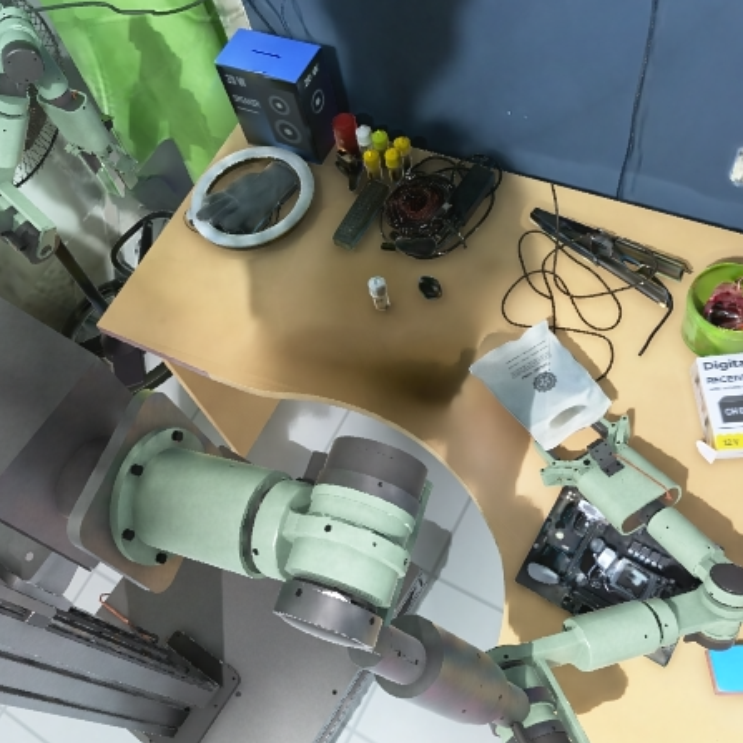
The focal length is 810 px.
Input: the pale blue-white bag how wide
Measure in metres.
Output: 0.18 m.
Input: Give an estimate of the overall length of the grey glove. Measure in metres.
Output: 0.19 m.
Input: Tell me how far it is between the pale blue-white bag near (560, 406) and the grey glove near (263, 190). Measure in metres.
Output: 0.74 m.
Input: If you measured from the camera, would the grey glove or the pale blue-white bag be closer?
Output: The pale blue-white bag.
